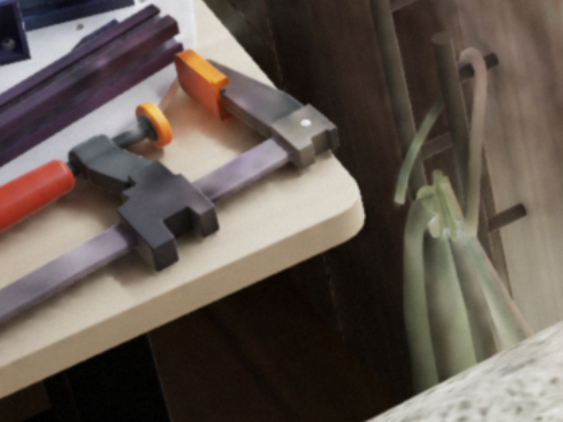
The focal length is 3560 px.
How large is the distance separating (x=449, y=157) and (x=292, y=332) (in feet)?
2.221

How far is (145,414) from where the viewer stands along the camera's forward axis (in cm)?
231.2

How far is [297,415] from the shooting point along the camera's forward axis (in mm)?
2899

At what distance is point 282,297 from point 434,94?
0.743m

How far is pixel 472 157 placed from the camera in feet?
7.050

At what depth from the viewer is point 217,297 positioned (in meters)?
1.868

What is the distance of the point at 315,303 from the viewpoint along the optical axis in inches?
110.99

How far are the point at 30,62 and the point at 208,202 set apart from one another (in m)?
0.188

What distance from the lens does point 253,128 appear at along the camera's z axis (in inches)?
76.45

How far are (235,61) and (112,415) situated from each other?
0.386 meters

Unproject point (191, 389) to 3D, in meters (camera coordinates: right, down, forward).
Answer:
(-0.075, 0.147, 2.946)

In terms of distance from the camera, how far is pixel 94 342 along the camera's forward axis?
1.847 m

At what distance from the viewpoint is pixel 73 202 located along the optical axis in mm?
1920

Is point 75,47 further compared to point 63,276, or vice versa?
point 75,47

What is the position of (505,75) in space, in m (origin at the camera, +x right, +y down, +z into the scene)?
(0.135, -0.081, 2.141)

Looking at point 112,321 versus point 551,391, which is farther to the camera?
point 112,321

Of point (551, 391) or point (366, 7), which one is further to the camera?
point (366, 7)
